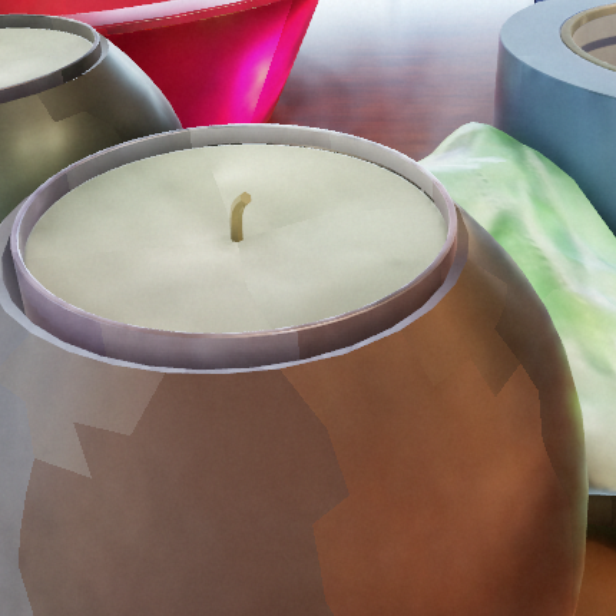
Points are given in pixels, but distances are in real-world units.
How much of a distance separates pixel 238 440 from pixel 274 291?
0.017m

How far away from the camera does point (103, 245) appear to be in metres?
0.103

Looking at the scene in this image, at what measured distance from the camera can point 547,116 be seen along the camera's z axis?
0.204m

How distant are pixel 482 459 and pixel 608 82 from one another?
0.420 feet

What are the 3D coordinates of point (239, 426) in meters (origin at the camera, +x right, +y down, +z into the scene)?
(-0.005, 0.009, 0.083)

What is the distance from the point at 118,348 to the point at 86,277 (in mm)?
12

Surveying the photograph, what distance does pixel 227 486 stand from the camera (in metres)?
0.083

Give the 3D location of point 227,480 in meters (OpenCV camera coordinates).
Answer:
(-0.006, 0.013, 0.083)

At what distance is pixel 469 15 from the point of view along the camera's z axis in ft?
1.134

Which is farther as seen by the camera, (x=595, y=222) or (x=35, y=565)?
(x=595, y=222)

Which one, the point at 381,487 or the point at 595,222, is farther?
the point at 595,222

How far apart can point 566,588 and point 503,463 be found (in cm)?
1.8

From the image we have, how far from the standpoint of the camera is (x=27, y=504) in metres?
0.087

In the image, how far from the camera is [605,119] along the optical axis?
7.56 inches

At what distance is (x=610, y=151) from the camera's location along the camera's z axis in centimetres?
19.3

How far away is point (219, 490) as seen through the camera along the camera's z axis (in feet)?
0.272
